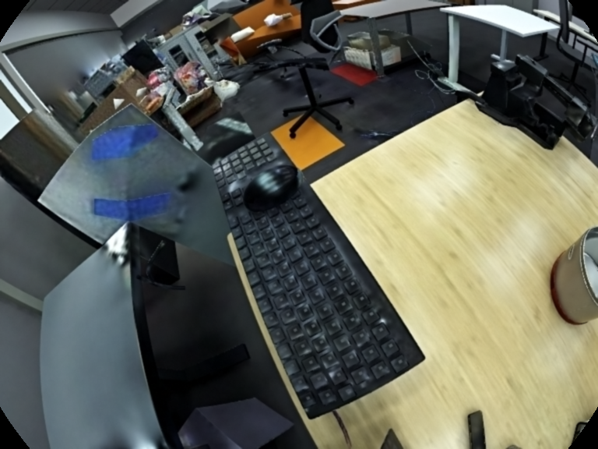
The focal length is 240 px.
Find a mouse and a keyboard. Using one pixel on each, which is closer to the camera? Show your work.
Mouse: pixel (258, 190), depth ≈ 31.5 cm
Keyboard: pixel (301, 254), depth ≈ 28.0 cm
Depths: 28.0 < 31.5
Answer: keyboard
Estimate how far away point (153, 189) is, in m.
0.462
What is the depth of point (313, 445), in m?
0.715
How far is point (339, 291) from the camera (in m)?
0.244
